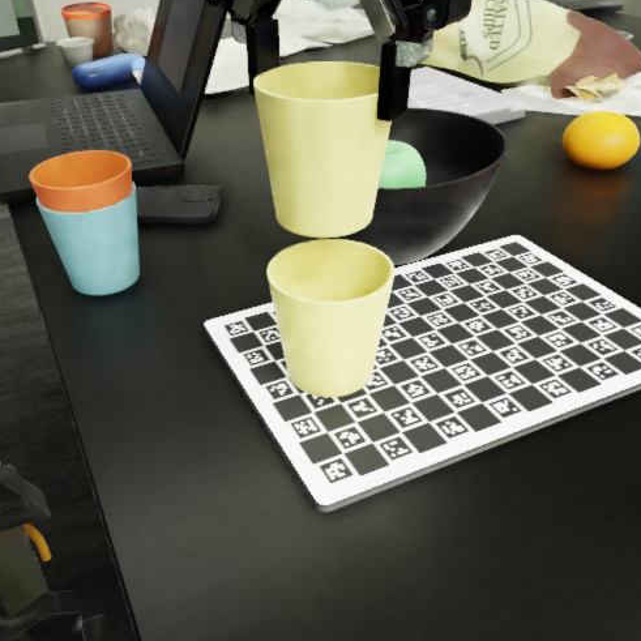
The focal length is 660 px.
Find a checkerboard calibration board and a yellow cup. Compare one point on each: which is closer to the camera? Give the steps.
Checkerboard calibration board: at (556, 349), depth ≈ 46.3 cm
Yellow cup: at (310, 175), depth ≈ 35.3 cm
Compare the depths: 35.3 < 46.3
Closer to the camera: yellow cup
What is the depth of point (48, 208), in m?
0.505
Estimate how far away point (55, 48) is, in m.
1.293
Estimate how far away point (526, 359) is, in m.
0.455
